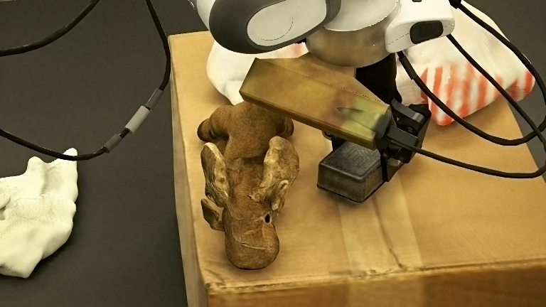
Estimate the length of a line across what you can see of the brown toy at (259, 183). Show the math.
Actual span: about 8.2 cm
Endpoints: (205, 187), (292, 182)
Span in the image = sqrt((292 - 205)^2 + (187 - 182)^2) = 87 px
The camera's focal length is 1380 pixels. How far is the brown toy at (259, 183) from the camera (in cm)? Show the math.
Distance = focal length * actual span / span in the image = 1380 * 8.2 / 87 = 130.1 cm
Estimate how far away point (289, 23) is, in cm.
111.0
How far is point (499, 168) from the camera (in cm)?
138.9
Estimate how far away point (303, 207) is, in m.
1.335
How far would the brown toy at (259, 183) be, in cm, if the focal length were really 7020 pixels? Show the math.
Distance = focal length * actual span / span in the image = 7020 * 8.2 / 87 = 661.7 cm
